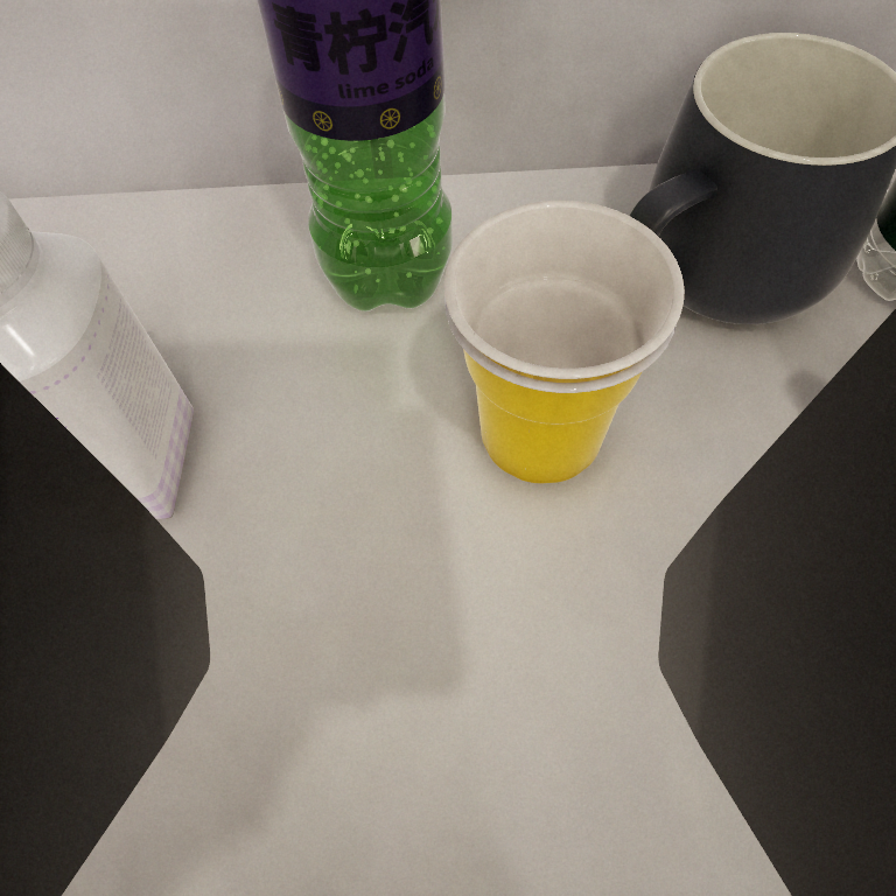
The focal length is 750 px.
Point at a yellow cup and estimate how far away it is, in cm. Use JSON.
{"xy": [565, 334], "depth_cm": 29.4}
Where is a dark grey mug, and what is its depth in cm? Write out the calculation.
Pixel: (771, 177)
Endpoints: (670, 131), (873, 225)
Size in the image = √((873 - 670)² + (225 - 131)²) = 224 px
True size ≈ 8.6 cm
Depth = focal length × true size / size in the image = 750 × 8.6 / 224 = 28.8 cm
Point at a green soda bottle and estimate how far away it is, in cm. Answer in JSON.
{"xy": [358, 56], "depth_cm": 23.5}
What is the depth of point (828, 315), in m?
0.34
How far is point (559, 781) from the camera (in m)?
0.24
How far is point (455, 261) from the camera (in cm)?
24.1
